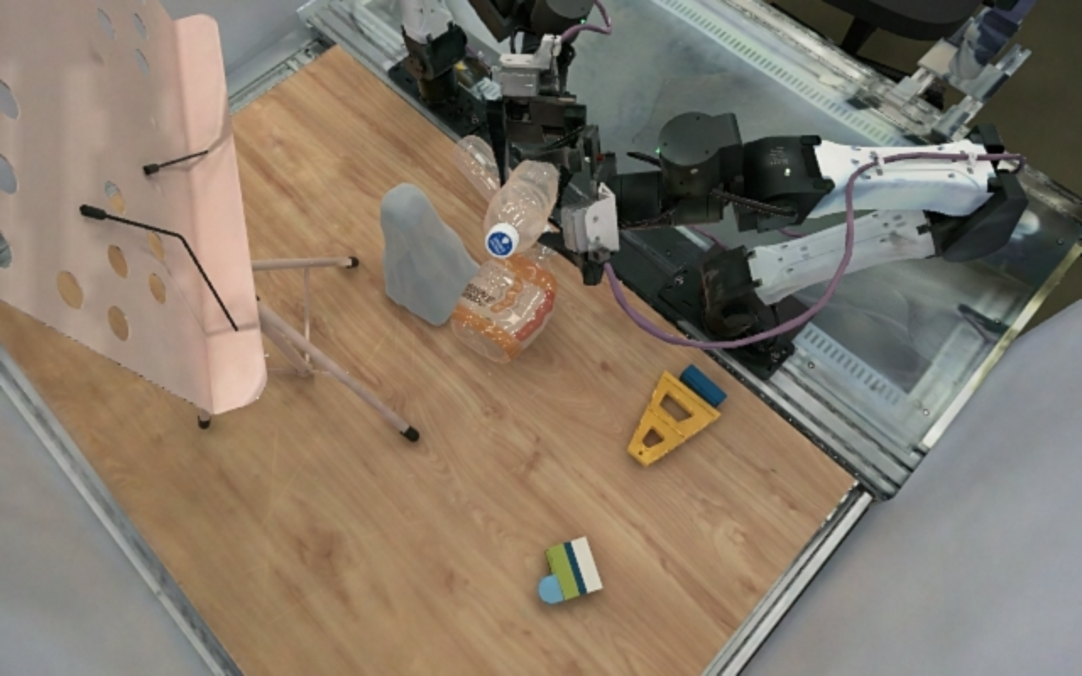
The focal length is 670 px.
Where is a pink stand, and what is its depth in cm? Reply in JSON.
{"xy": [54, 203], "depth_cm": 37.4}
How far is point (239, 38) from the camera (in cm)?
118.0
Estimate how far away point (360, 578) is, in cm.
83.8
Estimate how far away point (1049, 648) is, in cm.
38.2
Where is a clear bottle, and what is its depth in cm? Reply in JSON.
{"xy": [513, 207], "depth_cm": 66.8}
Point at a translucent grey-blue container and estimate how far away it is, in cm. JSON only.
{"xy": [438, 254], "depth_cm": 89.2}
